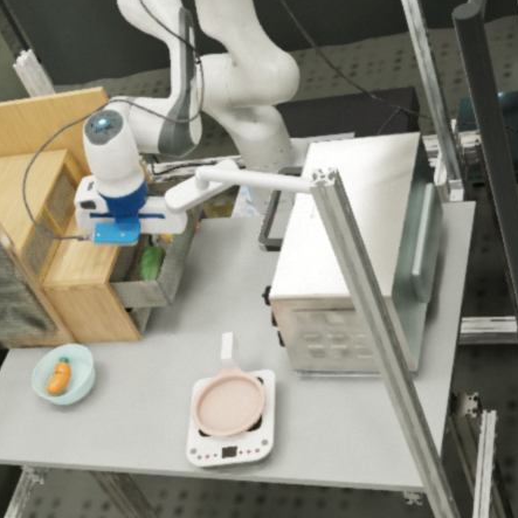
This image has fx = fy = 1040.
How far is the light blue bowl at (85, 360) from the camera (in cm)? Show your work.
Physical span ≈ 12.5 cm
Edge pixels: (42, 397), (89, 350)
Span in the image = √((89 - 42)² + (397 - 350)²) = 66 px
Depth = focal length × physical span / span in the image = 1040 × 12.5 / 66 = 197.0 cm
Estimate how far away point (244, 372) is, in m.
1.806
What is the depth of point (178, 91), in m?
1.774
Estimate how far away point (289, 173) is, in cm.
188.2
